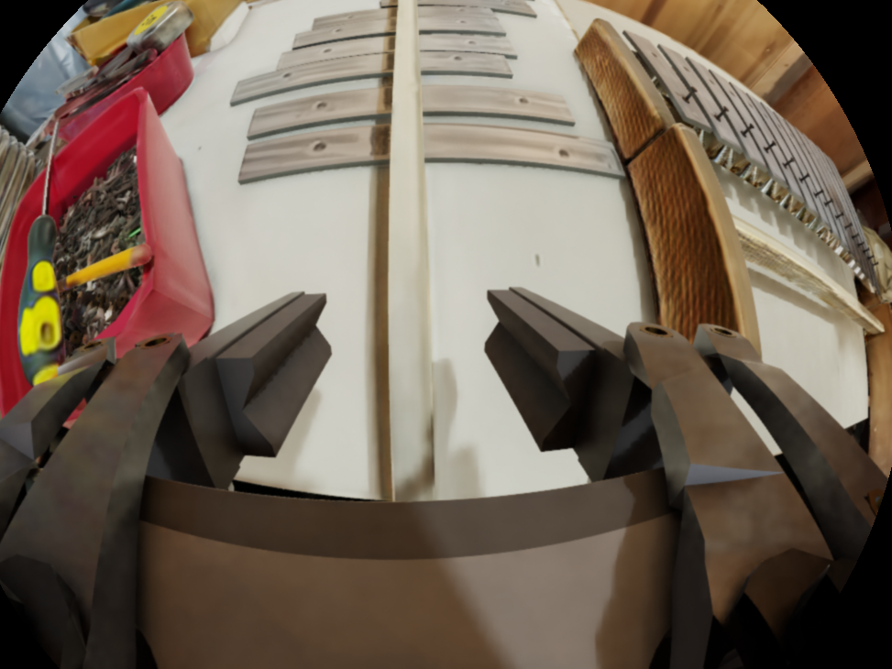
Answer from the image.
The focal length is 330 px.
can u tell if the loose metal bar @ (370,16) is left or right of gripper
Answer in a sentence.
The loose metal bar @ (370,16) is positioned to the gripper's left.

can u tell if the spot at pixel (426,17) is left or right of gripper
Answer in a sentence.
The spot at pixel (426,17) is positioned to the gripper's right.

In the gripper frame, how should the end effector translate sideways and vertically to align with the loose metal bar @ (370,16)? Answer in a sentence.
In the gripper's own frame, pointing the fingers straight at the loose metal bar @ (370,16) calls for a shift of 3.8 centimetres to the left and 26.2 centimetres up.

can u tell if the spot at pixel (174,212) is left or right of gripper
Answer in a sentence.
The spot at pixel (174,212) is positioned to the gripper's left.

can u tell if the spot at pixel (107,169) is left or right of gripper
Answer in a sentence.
The spot at pixel (107,169) is positioned to the gripper's left.

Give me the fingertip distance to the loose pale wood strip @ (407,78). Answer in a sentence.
The separation between the fingertips and the loose pale wood strip @ (407,78) measures 14.1 centimetres.

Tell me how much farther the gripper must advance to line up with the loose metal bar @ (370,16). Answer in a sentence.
Depth-wise, along the approach, the loose metal bar @ (370,16) lies in front of the fingers by 20.2 centimetres.

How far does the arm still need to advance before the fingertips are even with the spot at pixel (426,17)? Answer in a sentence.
The forward distance from the fingertips along the tool axis to the spot at pixel (426,17) is 19.7 centimetres.

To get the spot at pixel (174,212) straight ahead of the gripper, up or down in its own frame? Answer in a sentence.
For pointing at the spot at pixel (174,212), the required vertical shift in the gripper's frame is up.

